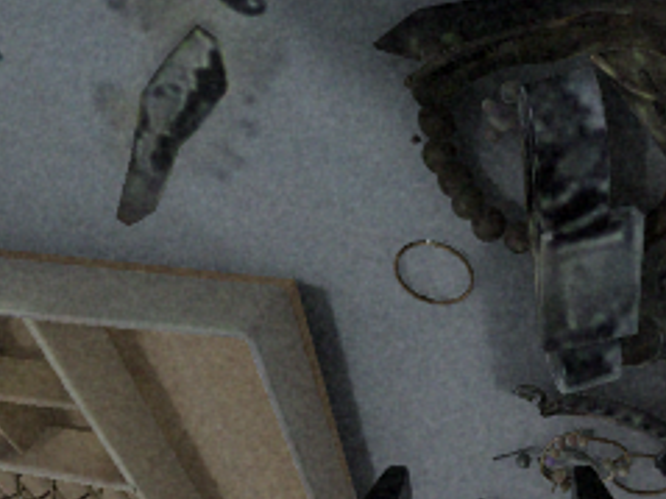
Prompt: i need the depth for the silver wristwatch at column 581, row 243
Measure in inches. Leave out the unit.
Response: 4.7

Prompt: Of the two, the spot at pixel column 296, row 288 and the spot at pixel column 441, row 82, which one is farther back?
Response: spot at pixel column 296, row 288

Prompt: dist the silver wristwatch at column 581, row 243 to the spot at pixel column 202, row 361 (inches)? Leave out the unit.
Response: 5.7

